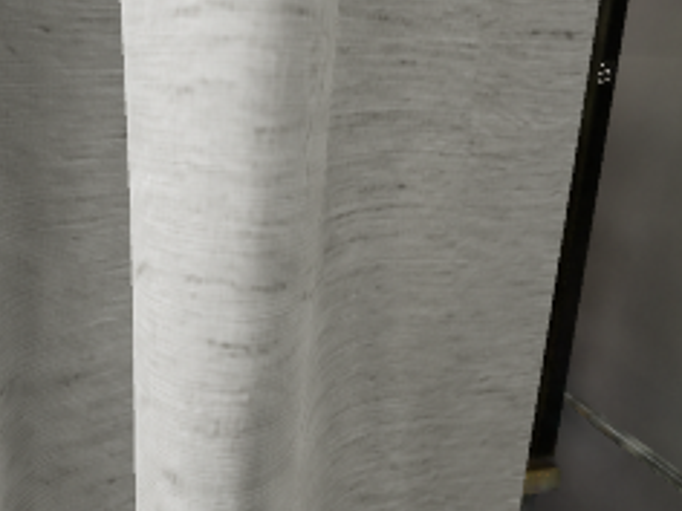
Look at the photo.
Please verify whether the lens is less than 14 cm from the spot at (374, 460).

No

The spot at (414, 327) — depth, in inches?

11.0 in

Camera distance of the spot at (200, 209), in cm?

11.8 cm

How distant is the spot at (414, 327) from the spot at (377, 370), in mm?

23 mm

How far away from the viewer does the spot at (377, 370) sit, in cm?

27.8 cm

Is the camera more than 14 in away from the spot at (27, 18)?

No

